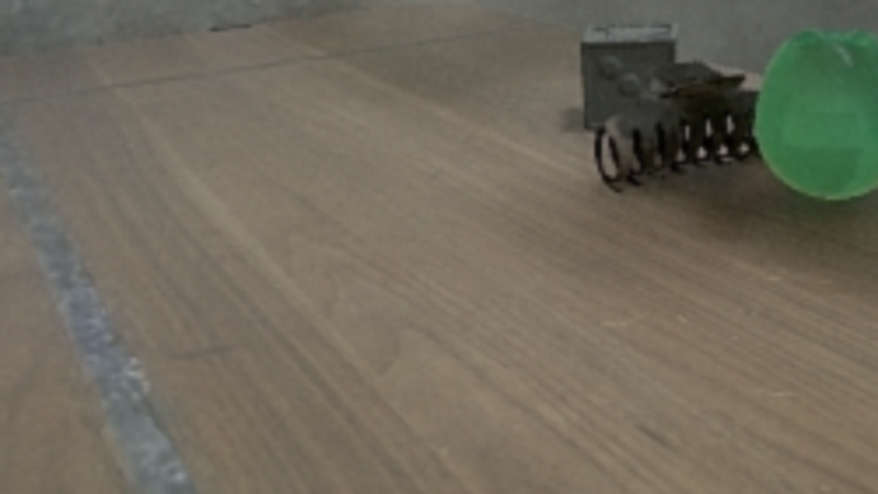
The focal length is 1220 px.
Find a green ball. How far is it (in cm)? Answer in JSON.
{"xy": [816, 134], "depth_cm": 52.9}
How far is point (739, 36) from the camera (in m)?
1.452
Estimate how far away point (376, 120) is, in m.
0.778
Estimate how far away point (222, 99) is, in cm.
87.6
